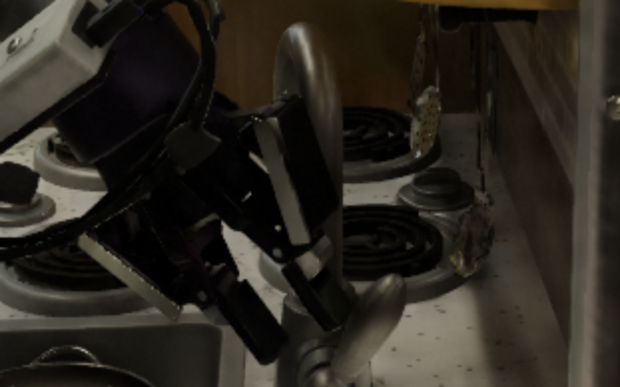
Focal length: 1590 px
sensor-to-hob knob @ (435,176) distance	107.2 cm.
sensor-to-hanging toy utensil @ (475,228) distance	82.7 cm.
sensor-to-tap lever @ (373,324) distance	72.2 cm.
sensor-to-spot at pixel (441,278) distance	93.7 cm.
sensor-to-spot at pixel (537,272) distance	96.4 cm.
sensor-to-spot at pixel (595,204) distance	63.2 cm.
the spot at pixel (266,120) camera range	67.6 cm.
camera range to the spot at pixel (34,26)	62.8 cm.
